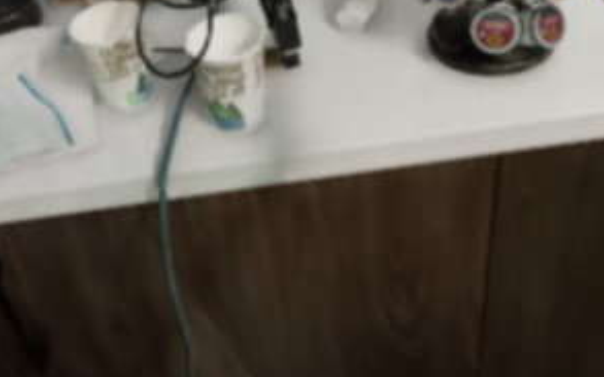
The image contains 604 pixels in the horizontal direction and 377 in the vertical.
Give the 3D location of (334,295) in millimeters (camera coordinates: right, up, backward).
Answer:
(41, -138, -1040)

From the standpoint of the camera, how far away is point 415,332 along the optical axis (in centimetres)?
111.8

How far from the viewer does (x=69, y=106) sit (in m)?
0.937

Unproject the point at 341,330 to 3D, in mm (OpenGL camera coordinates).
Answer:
(51, -193, -1098)

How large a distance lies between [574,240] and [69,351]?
680 mm

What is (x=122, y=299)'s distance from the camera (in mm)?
1002

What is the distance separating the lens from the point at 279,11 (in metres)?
0.857

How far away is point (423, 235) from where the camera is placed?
97.3 cm

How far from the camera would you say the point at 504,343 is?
1157mm

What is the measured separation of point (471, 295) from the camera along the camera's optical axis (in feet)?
3.509

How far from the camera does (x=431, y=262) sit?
3.319 ft

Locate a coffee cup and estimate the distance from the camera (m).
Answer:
(110, 52), 0.843 m
